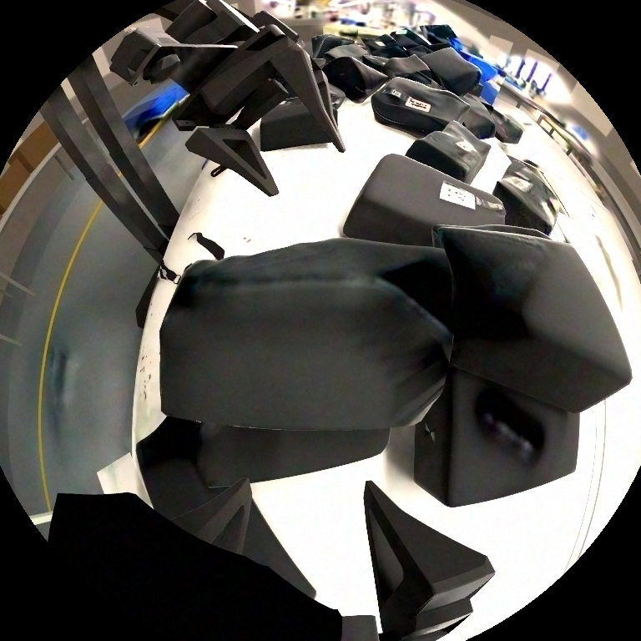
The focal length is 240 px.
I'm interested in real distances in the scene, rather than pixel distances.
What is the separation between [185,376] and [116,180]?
57.1 cm

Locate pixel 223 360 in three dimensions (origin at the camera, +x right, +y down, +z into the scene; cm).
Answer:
(-7.5, 3.1, 17.6)

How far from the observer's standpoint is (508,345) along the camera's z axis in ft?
0.446

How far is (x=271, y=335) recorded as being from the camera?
18.0cm

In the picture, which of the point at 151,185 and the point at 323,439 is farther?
the point at 151,185

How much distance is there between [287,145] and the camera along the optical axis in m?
0.469

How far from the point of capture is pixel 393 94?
435mm

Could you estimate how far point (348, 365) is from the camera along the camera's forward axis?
176mm

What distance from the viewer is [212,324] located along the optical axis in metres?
0.172

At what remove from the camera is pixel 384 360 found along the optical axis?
17.6 centimetres

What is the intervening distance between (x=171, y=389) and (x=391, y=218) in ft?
1.107

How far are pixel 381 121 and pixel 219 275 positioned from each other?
2.302 feet

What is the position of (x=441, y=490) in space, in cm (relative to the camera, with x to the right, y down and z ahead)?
(12.5, 17.6, 18.6)

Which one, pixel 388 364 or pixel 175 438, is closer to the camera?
pixel 388 364

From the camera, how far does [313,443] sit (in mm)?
219

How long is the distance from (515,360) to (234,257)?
0.774 ft

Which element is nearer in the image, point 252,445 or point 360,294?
point 360,294

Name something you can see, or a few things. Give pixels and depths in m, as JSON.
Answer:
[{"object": "black bag", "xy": [390, 103], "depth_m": 0.447}]
